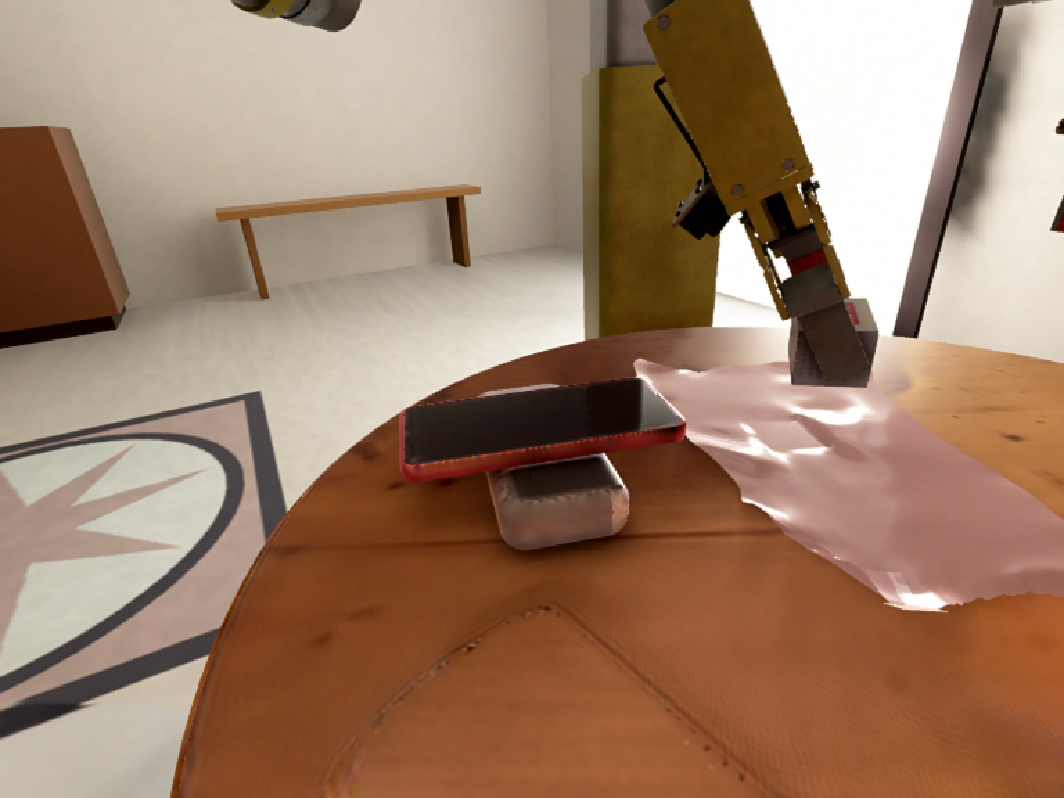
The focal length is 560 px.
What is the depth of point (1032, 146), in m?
1.556
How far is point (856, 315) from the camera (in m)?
0.329
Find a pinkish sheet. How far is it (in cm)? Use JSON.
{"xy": [855, 486], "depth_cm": 33.0}
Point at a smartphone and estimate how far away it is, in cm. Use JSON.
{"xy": [628, 426], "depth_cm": 33.1}
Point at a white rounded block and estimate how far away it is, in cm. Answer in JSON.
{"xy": [601, 504], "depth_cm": 29.1}
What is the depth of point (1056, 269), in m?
1.575
